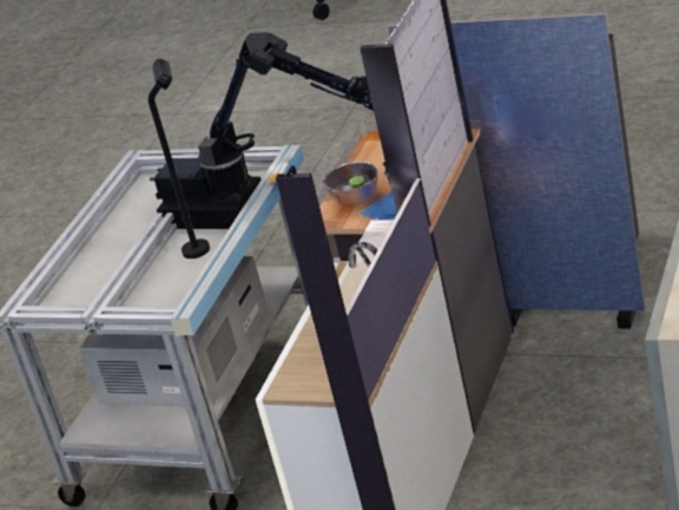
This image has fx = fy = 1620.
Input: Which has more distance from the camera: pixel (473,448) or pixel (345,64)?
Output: pixel (345,64)
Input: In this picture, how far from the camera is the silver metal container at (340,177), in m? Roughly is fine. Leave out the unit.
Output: 3.4
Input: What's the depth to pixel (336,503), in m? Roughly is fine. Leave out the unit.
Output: 3.0
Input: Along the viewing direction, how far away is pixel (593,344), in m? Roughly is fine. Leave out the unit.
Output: 3.6
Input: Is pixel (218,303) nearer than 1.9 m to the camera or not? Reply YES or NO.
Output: NO.
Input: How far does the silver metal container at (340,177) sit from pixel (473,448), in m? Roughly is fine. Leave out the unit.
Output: 0.6
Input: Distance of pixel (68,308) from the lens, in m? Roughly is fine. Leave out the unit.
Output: 3.2
